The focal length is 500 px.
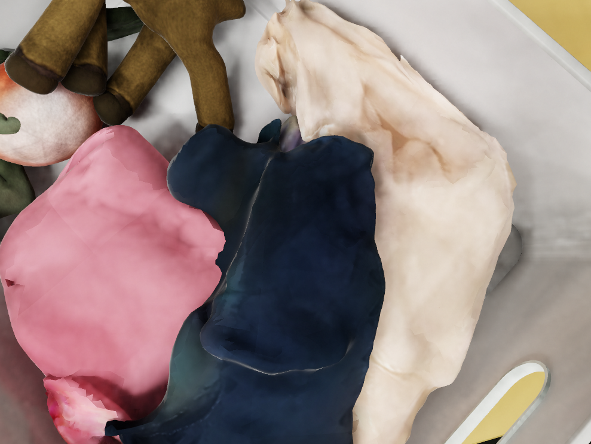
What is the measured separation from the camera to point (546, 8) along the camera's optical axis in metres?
0.379

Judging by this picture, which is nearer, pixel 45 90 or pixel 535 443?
pixel 535 443

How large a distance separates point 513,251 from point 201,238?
22.4 cm

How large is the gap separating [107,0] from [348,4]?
0.195m

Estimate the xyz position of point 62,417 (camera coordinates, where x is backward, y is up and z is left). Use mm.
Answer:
(-232, -89, 107)

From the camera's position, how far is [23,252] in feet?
0.860

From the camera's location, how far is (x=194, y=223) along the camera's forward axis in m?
0.275

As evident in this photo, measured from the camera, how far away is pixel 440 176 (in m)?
0.261

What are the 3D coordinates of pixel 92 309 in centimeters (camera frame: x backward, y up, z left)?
(-25.5, -4.4, 10.3)

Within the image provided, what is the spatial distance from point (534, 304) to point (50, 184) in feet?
1.087

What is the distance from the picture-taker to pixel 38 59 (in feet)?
0.886

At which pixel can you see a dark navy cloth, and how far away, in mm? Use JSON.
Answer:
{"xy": [284, 388], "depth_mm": 237}

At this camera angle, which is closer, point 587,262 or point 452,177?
point 452,177

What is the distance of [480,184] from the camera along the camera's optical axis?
0.842ft

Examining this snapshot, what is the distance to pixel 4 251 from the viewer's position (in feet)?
0.882

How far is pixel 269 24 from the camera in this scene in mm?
288

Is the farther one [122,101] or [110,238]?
[122,101]

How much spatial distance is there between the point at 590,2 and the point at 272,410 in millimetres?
377
